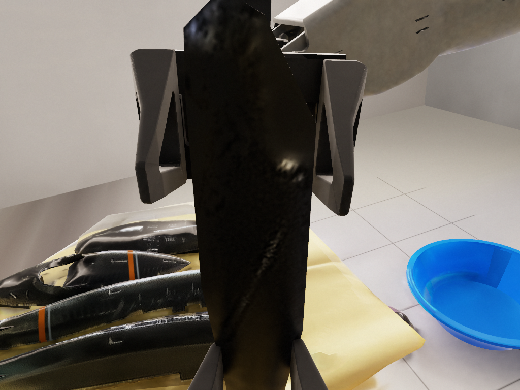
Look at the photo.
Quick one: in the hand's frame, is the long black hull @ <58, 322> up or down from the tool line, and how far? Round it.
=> Move the gripper 0.22 meters down.
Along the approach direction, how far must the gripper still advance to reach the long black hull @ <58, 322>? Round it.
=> It's 0.19 meters.
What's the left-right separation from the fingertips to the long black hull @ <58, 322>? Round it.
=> 0.23 meters left, roughly.
